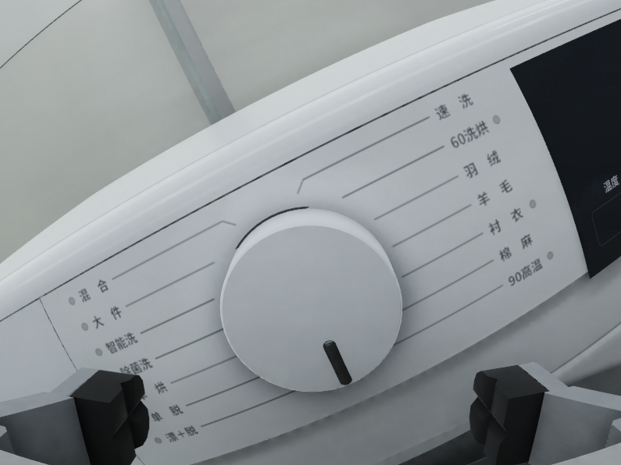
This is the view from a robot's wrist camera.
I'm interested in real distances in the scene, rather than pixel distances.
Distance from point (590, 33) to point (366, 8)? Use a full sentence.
distance from point (366, 8) to point (590, 33) is roughly 57.7 centimeters
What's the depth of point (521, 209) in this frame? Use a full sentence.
The camera sees point (521, 209) at a depth of 12.9 centimeters.
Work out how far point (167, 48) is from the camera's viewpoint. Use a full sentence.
In this image, the depth of point (167, 48) is roughly 62.5 centimeters.
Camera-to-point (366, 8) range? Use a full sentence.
From the look of it, point (366, 8) is 61.4 centimeters from the camera.
